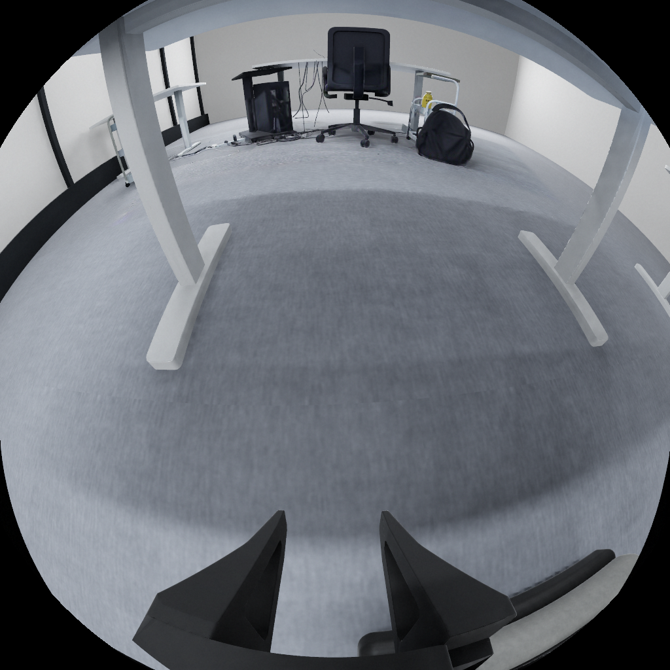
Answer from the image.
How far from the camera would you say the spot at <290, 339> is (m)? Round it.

0.58 m.

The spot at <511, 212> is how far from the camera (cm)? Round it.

105 cm.

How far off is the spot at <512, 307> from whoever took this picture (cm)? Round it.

64 cm.

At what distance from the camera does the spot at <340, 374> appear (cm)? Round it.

53 cm.

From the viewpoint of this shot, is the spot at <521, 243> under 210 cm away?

Yes.

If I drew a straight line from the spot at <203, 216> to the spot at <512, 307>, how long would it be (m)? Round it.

1.21 m.

